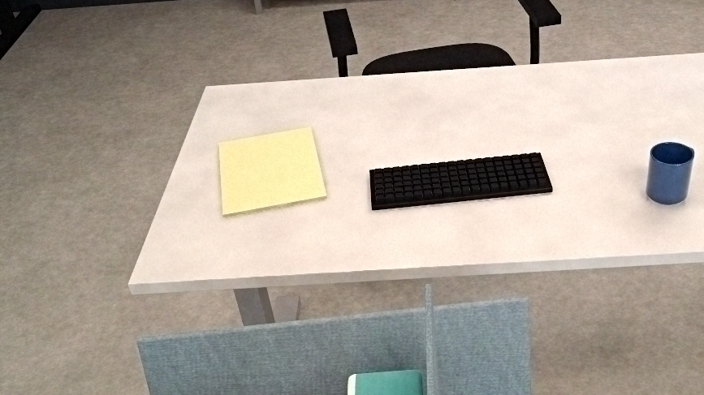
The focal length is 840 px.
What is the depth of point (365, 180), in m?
1.736
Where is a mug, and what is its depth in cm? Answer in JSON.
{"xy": [667, 184], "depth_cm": 156.4}
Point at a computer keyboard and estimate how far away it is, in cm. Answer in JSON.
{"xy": [525, 178], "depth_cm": 167.7}
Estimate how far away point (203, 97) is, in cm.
206.7
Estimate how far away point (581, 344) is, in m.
2.311
